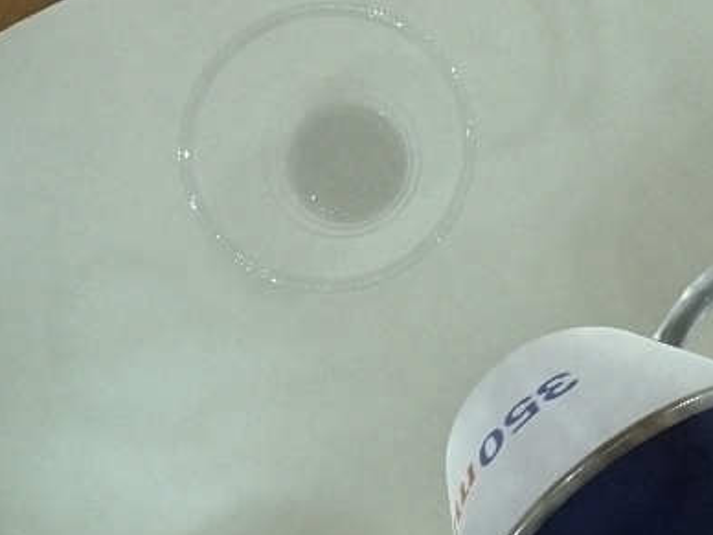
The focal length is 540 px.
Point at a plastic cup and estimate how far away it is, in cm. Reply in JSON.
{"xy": [339, 109], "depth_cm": 24.3}
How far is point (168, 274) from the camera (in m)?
0.238
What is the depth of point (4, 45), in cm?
23.4
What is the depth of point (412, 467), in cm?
24.3
